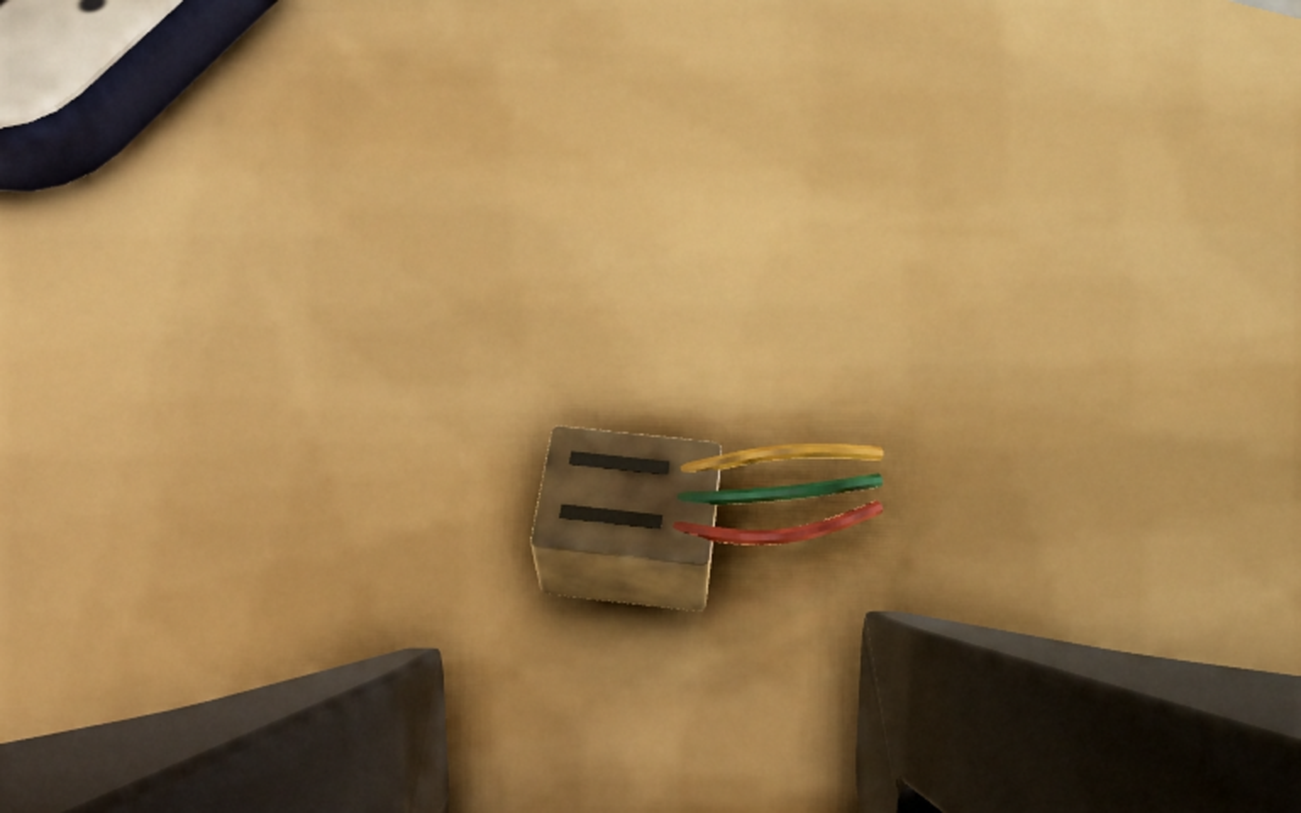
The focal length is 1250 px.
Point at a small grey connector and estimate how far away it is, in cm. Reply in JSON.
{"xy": [593, 502], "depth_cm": 9.8}
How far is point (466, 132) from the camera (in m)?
0.133
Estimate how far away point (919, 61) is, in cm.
13.8
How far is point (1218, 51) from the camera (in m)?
0.138
